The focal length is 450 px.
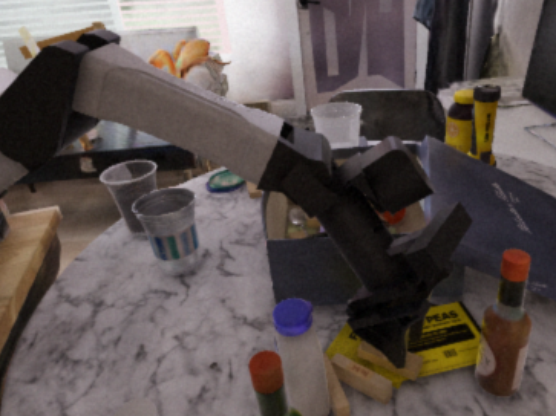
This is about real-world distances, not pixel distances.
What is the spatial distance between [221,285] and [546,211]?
21.38 inches

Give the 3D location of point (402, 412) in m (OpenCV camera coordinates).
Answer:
(0.138, 0.225, 0.487)

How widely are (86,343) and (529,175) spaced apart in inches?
34.59

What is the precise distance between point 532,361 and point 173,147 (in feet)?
6.490

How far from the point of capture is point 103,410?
55.1cm

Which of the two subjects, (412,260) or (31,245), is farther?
(31,245)

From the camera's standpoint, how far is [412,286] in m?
0.430

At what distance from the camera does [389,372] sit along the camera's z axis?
1.732 feet

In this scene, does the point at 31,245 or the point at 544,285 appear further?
the point at 31,245

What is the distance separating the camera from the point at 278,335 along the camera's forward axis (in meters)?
0.457

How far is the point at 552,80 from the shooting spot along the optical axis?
1414mm

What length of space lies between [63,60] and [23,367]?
0.441 metres

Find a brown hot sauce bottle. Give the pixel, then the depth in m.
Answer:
(506, 378), 0.463 m

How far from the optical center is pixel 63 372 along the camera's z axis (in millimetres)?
612

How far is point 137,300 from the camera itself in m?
0.718

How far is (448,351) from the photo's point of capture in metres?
0.541

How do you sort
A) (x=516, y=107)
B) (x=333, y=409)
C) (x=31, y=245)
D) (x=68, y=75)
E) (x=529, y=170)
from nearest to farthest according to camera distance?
(x=68, y=75) < (x=333, y=409) < (x=31, y=245) < (x=529, y=170) < (x=516, y=107)

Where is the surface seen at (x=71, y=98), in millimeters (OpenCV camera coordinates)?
(-178, -96, 407)
